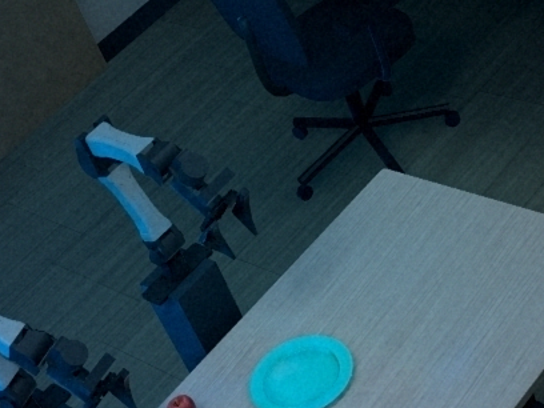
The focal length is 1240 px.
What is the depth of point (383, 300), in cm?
292.5
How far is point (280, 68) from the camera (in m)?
4.152
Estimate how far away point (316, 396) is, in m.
2.763
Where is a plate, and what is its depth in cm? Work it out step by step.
Pixel: (323, 376)
Endpoints: (252, 401), (350, 352)
Size in the image = sqrt((350 - 252)^2 + (401 - 352)^2) = 110 px
True size ≈ 24.8 cm
Depth = focal length * true size / size in the image = 1240 * 24.8 / 110 = 279.6 cm
